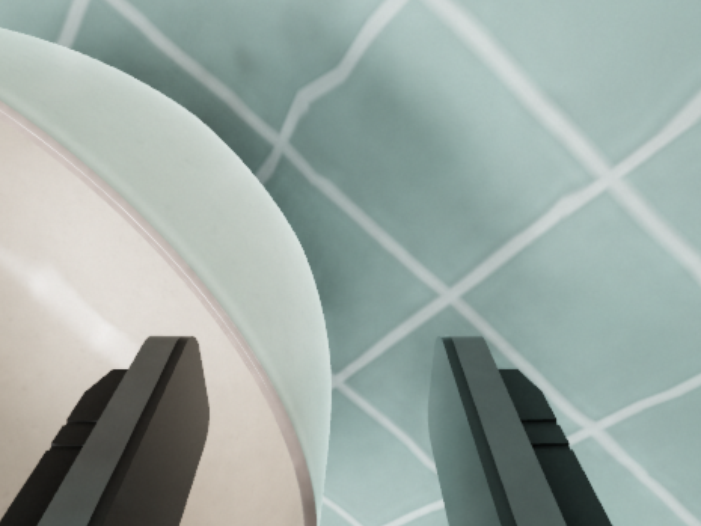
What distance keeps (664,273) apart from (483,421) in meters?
0.057

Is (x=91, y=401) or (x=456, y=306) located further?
(x=456, y=306)

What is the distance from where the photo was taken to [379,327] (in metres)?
0.118

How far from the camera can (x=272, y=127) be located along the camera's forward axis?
0.099m

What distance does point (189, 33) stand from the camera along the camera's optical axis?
0.094m

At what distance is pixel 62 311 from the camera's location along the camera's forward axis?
0.128 m

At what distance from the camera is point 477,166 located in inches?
3.72

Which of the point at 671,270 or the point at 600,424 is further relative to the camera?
the point at 600,424

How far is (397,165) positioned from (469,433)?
0.054 meters

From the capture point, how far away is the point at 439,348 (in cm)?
7.9

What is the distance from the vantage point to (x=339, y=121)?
0.315 feet

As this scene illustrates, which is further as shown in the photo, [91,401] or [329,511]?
[329,511]

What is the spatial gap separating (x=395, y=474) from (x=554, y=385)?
0.053 m

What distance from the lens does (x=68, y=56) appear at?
62 millimetres

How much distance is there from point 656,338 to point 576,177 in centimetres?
3.9

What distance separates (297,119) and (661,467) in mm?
113

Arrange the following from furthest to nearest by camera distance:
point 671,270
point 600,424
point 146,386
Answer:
point 600,424 > point 671,270 > point 146,386

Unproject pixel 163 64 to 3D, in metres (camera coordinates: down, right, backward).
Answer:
(-0.039, -0.037, -0.098)

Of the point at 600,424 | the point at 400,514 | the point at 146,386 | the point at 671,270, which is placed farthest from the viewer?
the point at 400,514

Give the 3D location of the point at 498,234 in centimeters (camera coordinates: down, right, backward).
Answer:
(-0.6, 2.9, -10.0)

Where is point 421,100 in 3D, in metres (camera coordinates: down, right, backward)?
(-0.030, 0.013, -0.091)

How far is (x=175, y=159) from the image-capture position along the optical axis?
0.187ft

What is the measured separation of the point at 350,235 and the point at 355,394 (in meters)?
0.045
